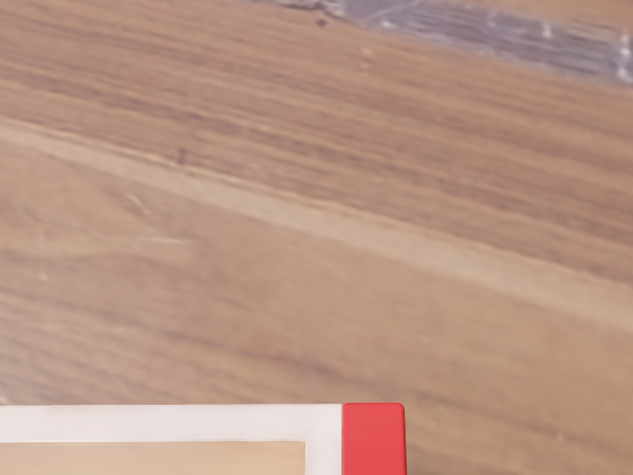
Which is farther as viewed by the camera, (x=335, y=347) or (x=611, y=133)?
(x=611, y=133)

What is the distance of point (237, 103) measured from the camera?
0.906 ft

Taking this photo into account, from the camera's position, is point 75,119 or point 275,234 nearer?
point 275,234

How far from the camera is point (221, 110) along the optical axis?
0.903ft

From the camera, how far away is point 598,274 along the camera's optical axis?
24.5 cm

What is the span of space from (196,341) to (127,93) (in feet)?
0.28

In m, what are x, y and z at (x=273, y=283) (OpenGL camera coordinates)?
(-0.012, -0.012, -0.247)

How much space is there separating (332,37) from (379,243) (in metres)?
0.07

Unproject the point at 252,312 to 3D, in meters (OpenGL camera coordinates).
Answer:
(-0.017, -0.020, -0.244)

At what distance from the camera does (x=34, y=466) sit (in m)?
0.15

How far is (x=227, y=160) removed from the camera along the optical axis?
267mm

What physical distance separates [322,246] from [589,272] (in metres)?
0.07

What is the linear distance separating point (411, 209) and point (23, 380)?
113 millimetres

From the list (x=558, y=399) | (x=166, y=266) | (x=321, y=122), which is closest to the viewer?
(x=558, y=399)

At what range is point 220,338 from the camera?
240 millimetres

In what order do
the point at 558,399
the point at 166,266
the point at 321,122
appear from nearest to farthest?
the point at 558,399
the point at 166,266
the point at 321,122

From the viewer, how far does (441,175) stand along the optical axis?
0.26 meters

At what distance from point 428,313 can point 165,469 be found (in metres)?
0.11

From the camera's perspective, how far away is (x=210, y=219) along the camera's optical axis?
25.7cm

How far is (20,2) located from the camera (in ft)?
0.98

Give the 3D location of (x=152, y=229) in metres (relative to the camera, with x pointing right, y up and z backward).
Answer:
(-0.046, 0.002, -0.257)

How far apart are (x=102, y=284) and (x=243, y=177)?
0.05 m

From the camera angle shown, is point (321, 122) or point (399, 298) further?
point (321, 122)
